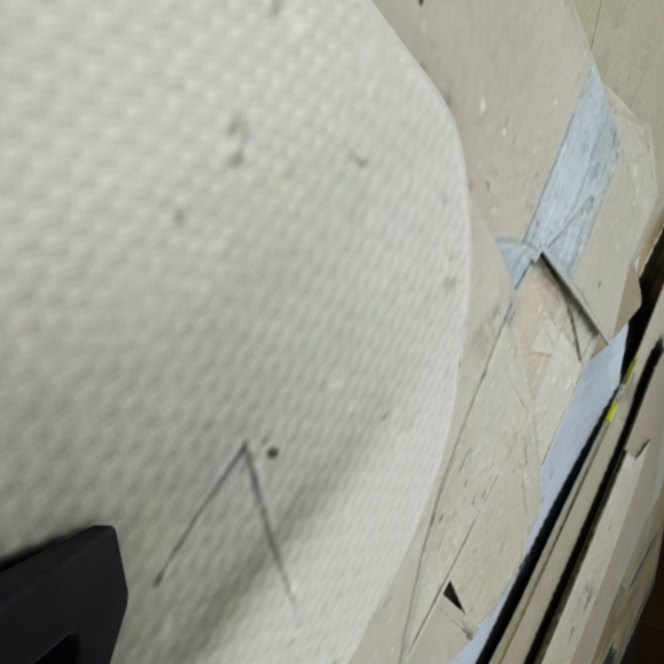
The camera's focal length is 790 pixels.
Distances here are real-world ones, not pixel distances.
The straight-line distance between the spot at (135, 568) and the spot at (77, 114) is 6.8cm.
From the lens, the spot at (135, 568) is about 12.4cm away.
Along the camera's viewing axis, the spot at (260, 204) is 12.2cm out.
Of the spot at (536, 274) and the spot at (77, 114), the one farther from the camera is the spot at (536, 274).
